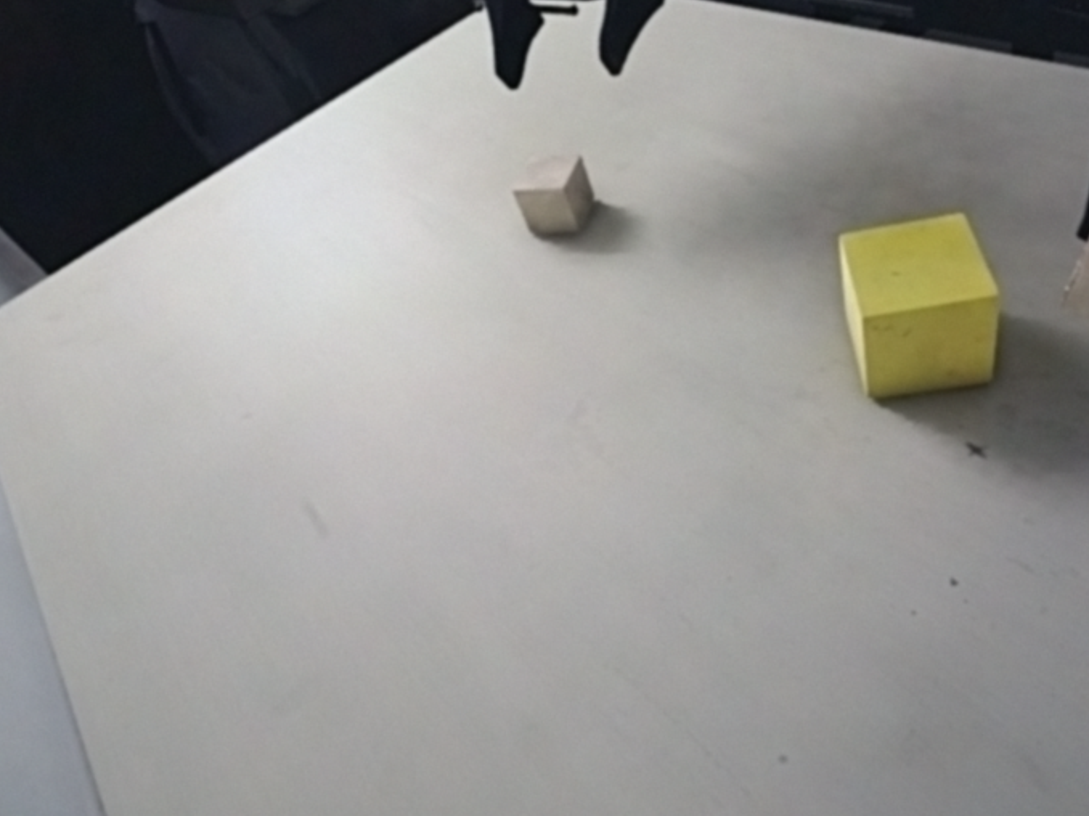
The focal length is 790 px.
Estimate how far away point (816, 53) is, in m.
0.647
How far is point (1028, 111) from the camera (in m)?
0.526
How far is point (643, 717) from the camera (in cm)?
32.3
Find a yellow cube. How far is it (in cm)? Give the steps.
Pixel: (956, 341)
Endpoints: (910, 221), (935, 390)
Apparent span = sqrt((935 - 910)^2 + (390 - 221)^2) = 171 px
Actual span ≈ 8.4 cm
Distance from the camera = focal length * actual span / apparent span = 790 * 8.4 / 171 = 38.8 cm
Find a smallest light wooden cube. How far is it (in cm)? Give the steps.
Pixel: (546, 183)
Endpoints: (553, 156), (553, 232)
Apparent span = 232 - 156 = 76 px
Actual span ≈ 5.4 cm
Distance from the camera = focal length * actual span / apparent span = 790 * 5.4 / 76 = 56.1 cm
